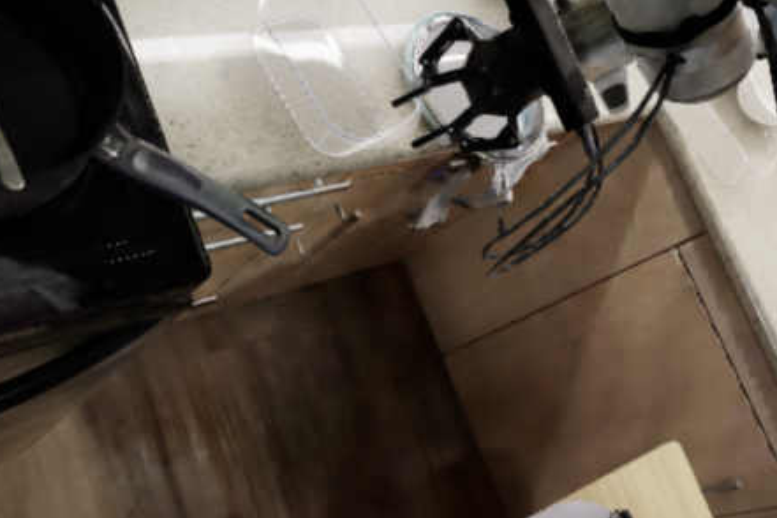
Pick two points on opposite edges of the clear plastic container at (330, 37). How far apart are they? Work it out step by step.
Real size ≈ 13.4 cm
Edge pixels: (278, 94), (382, 30)
Size in the image = √((382 - 278)² + (94 - 30)²) = 122 px
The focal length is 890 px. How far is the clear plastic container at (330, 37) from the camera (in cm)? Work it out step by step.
Depth = focal length · real size / size in the image = 890 · 13.4 / 122 = 97.8 cm
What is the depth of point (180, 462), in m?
1.57
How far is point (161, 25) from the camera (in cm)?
86.5
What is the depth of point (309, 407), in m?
1.75
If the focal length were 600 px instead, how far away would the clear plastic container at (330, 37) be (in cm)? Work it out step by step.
Depth = focal length · real size / size in the image = 600 · 13.4 / 122 = 65.9 cm
